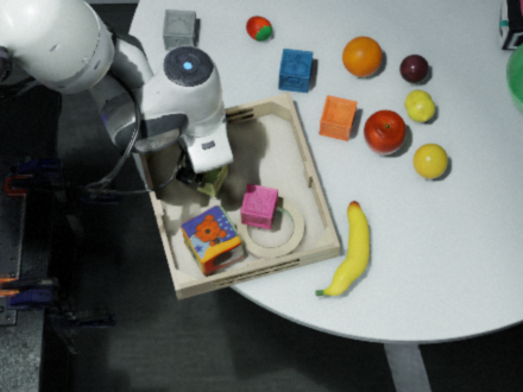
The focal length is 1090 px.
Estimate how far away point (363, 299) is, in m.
1.818
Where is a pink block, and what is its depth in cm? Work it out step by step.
Pixel: (257, 196)
Opposite edges: (255, 226), (263, 186)
Apparent size = √((263 − 255)² + (226 − 186)²) = 41 px
Physical size ≈ 7.1 cm
Distance from the camera = focal length × physical size / apparent size = 1090 × 7.1 / 41 = 188.8 cm
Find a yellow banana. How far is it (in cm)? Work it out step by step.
Pixel: (360, 259)
Opposite edges: (334, 295), (365, 216)
Apparent size = √((365 − 334)² + (295 − 216)²) = 85 px
Physical size ≈ 14.7 cm
Distance from the camera = focal length × physical size / apparent size = 1090 × 14.7 / 85 = 188.5 cm
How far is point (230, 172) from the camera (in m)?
1.890
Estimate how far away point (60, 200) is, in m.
1.886
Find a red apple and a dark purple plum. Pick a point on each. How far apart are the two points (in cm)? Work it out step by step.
Red apple: at (385, 128), depth ≈ 184.1 cm
Dark purple plum: at (417, 68), depth ≈ 190.2 cm
Offset in the image plane ≈ 13.0 cm
Depth offset = 190.2 − 184.1 = 6.1 cm
Total distance = √(offset in the image plane² + depth offset²) = √(13.0² + 6.1²) = 14.4 cm
